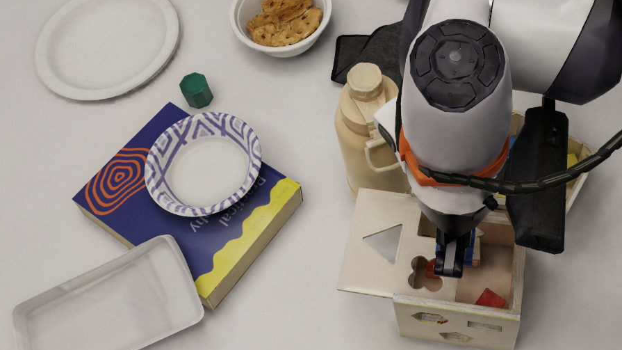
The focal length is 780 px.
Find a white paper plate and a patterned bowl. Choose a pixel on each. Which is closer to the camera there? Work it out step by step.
White paper plate: pixel (74, 52), depth ≈ 122.2 cm
Patterned bowl: pixel (213, 158), depth ≈ 106.1 cm
Depths: 106.1 < 122.2
Answer: patterned bowl
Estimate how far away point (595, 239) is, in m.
1.026
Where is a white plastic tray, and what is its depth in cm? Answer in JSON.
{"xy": [110, 312], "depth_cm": 96.8}
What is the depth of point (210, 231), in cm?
100.6
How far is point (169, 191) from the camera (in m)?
1.025
